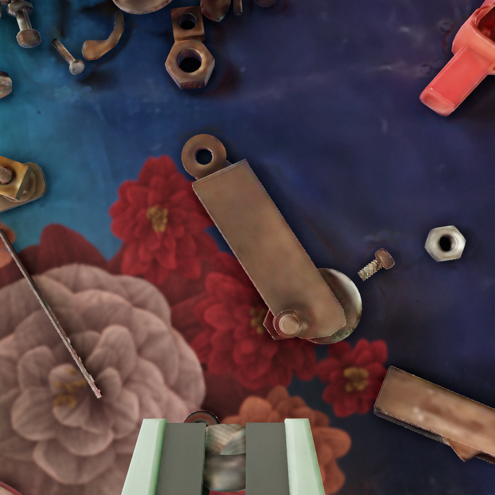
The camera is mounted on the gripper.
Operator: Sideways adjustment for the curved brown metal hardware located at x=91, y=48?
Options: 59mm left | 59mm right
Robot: 59mm left
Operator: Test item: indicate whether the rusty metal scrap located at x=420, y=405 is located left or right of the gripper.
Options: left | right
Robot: right
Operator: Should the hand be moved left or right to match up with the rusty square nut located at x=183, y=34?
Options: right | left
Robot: left
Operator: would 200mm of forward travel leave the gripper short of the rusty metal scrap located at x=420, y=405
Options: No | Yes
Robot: No
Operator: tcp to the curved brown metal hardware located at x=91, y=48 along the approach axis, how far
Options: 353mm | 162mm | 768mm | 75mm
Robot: 162mm
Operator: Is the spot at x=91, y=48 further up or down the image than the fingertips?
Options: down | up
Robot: up
